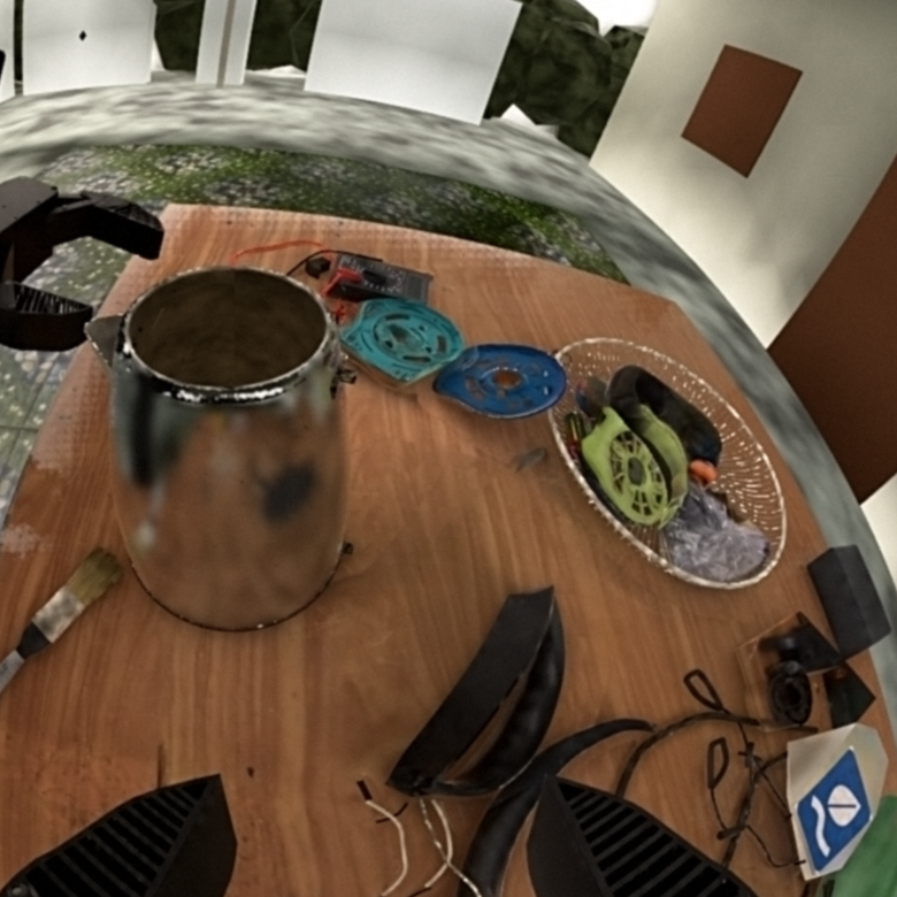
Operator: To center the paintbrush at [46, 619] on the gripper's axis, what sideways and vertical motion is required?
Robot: The alignment correction needed for the paintbrush at [46, 619] in the tool frame is 0.220 m to the left and 0.048 m down.
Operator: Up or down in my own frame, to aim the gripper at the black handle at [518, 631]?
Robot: To aim directly at the black handle at [518, 631], the end effector must shift, in its own frame, down.
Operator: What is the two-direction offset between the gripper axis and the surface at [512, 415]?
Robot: In the gripper's frame, pointing the fingers straight at the surface at [512, 415] calls for a shift of 0.109 m to the right and 0.070 m up.
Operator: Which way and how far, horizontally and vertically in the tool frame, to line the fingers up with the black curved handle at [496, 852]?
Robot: It's 0.061 m to the right and 0.170 m down.
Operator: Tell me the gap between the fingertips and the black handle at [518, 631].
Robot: My estimate: 0.249 m.
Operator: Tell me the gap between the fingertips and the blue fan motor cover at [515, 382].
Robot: My estimate: 0.433 m.
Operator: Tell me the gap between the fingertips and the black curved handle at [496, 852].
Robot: My estimate: 0.212 m.
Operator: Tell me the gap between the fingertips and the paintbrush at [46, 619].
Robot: My estimate: 0.272 m.
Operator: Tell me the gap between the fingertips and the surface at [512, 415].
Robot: My estimate: 0.382 m.
